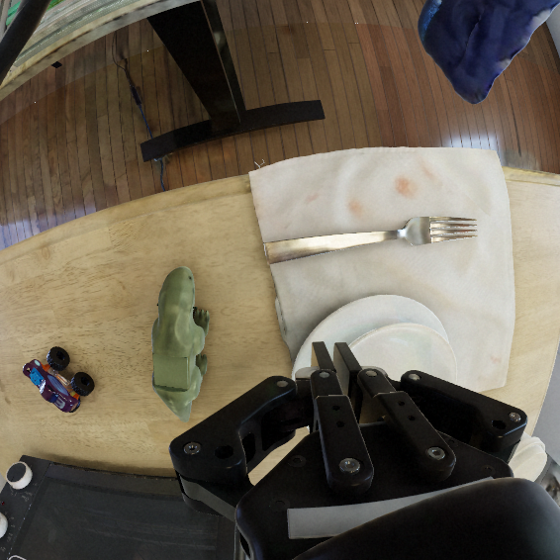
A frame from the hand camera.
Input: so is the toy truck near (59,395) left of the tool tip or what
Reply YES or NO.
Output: YES
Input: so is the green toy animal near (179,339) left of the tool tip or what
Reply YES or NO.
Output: YES
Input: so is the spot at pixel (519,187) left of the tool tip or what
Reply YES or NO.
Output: NO
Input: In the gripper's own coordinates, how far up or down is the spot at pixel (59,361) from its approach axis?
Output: down by 5.5 cm
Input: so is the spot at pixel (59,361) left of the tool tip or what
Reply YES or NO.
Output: YES
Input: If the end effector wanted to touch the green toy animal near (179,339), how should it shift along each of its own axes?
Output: left by 10.4 cm, down by 1.3 cm and forward by 5.9 cm
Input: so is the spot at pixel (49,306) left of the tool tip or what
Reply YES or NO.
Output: YES
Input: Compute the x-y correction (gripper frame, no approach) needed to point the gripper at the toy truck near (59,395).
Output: left by 25.8 cm and down by 8.4 cm
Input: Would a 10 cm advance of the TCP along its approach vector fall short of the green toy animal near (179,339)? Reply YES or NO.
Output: NO
